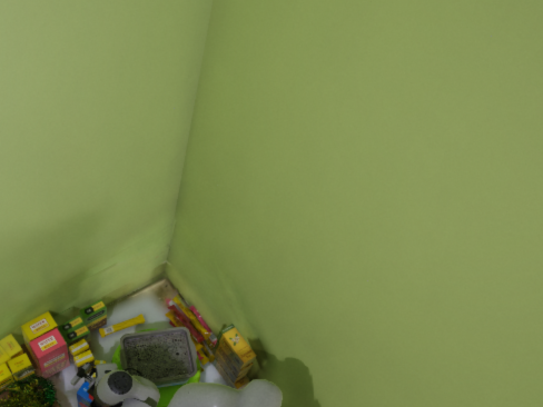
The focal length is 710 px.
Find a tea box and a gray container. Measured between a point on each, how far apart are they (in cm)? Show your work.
Tea box: pixel (237, 355), depth ≈ 240.2 cm
Gray container: pixel (124, 358), depth ≈ 241.6 cm
Offset in the image plane ≈ 38.4 cm
Depth offset = 241.6 - 240.2 = 1.4 cm
Straight-line distance = sqrt(offset in the image plane^2 + depth offset^2) = sqrt(38.4^2 + 1.4^2) = 38.4 cm
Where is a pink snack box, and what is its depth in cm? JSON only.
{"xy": [48, 361], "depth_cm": 241.1}
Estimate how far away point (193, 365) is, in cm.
243.9
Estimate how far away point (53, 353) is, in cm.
237.2
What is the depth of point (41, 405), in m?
2.287
